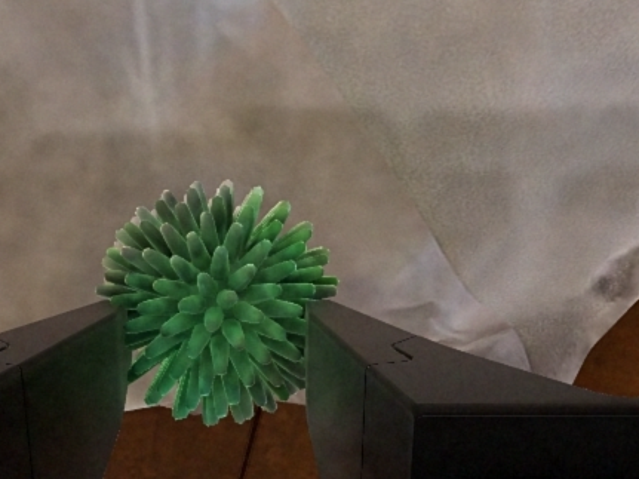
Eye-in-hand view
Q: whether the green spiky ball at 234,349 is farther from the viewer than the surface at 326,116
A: No
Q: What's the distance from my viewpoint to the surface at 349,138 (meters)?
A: 0.203 m or so.
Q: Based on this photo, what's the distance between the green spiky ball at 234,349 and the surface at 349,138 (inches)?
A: 2.2 in
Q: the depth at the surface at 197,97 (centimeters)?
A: About 19.2 cm.
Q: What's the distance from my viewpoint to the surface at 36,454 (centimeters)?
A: Estimated at 12.3 cm.
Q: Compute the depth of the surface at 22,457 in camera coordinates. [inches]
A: The surface at 22,457 sits about 4.7 in away.
